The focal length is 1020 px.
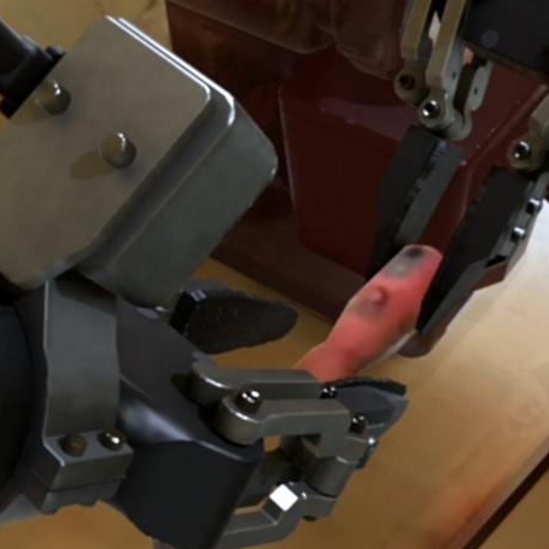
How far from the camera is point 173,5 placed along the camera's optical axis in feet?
1.683

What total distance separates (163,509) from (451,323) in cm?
35.0

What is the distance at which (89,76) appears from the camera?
0.189 metres

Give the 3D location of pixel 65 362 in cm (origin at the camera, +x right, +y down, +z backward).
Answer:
(-3.8, 1.6, -18.7)

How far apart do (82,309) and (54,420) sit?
0.021m

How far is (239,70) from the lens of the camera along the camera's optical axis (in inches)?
20.22

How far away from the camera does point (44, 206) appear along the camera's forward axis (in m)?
0.183

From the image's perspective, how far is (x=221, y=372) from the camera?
22.0cm

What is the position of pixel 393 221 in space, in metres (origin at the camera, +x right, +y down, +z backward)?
(0.039, -0.017, -0.327)

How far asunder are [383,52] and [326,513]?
0.789ft

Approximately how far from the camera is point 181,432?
20.2cm

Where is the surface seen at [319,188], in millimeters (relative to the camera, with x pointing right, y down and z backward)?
(22, -42, -499)

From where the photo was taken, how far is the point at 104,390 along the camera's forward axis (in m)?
0.194

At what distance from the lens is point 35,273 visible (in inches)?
7.04

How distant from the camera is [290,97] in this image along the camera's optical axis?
46.8cm

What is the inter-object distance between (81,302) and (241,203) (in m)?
0.036

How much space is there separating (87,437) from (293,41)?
31.4 cm

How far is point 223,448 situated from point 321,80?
0.989 feet
